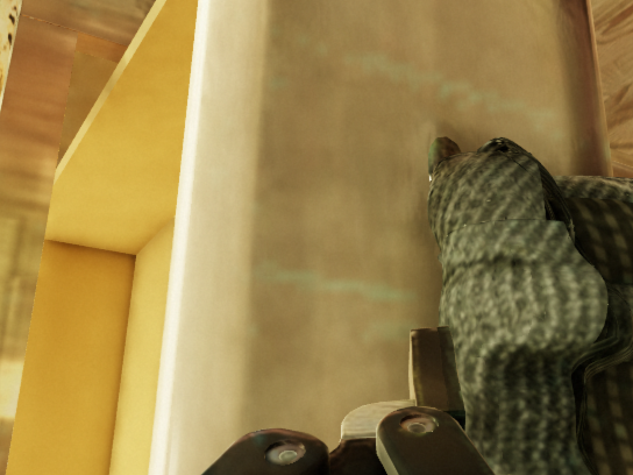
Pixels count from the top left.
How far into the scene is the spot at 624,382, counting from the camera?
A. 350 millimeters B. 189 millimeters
B
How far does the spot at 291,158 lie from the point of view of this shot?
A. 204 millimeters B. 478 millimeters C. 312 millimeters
A
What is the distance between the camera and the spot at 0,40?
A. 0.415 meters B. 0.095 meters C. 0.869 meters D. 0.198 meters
A
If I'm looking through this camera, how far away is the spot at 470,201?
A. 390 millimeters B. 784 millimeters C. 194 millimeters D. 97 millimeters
C
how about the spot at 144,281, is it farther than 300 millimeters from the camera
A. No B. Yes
B
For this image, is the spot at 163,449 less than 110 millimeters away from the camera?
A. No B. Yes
A
